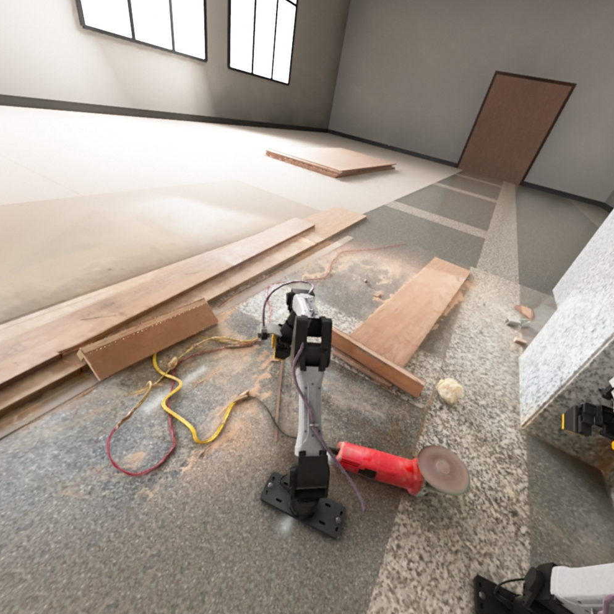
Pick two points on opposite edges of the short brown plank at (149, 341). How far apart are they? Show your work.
True size: about 10.7 cm
Edge pixels: (141, 323), (155, 353)
Apparent size = sqrt((155 - 141)^2 + (353 - 323)^2) = 33 px
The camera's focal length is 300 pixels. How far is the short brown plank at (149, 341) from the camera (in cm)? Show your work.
Distance = focal length * true size / apparent size = 300 * 10.7 / 33 = 97.3 cm
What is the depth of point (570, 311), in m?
1.112
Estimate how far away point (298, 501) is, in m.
0.650
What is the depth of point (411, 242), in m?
2.461
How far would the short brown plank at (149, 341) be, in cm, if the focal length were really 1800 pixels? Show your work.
Distance = focal length * true size / apparent size = 1800 * 10.7 / 33 = 583.6 cm
